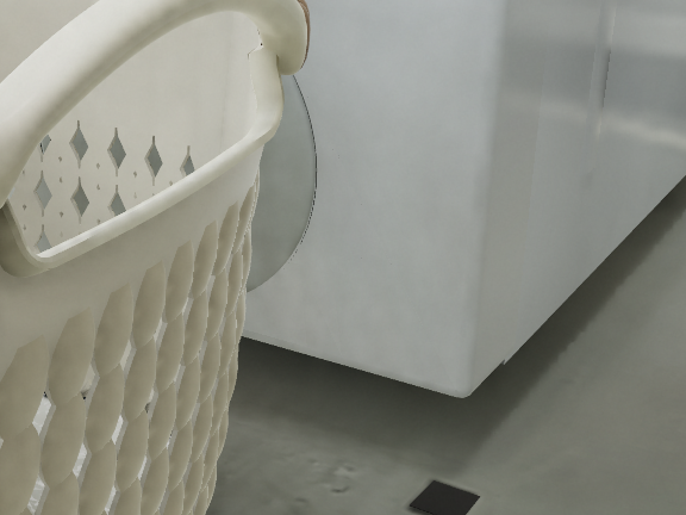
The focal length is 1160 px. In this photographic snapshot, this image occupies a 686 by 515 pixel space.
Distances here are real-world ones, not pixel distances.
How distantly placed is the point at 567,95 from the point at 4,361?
247mm

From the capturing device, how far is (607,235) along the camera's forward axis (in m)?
0.468

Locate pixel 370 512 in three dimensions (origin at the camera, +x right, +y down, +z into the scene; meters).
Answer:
(0.008, 0.077, 0.350)

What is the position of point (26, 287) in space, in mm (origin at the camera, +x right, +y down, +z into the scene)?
(-46, 4, 171)

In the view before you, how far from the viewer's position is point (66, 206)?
33.8cm

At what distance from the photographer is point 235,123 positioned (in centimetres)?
29.1

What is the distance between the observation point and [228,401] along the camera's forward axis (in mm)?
288

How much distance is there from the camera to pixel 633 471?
37.8 centimetres

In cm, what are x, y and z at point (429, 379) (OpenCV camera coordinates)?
(2.6, 3.7, 35.4)

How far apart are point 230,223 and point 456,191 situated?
10.2 centimetres

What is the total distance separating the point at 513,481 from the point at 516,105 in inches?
4.78

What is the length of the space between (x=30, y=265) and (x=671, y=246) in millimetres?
469

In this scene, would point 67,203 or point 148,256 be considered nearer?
point 148,256

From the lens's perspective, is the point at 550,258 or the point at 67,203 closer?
the point at 67,203

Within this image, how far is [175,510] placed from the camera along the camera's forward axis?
259 millimetres

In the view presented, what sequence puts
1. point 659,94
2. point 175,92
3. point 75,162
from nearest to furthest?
point 175,92 < point 75,162 < point 659,94

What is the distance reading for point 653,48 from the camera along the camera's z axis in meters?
0.469

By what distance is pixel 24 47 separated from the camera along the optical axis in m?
0.329

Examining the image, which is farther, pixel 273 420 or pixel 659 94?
pixel 659 94

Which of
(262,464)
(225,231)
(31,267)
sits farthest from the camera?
(262,464)

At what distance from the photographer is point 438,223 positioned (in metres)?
0.335

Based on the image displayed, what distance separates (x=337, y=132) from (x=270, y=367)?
0.125 m

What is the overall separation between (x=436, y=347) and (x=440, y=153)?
6.0cm
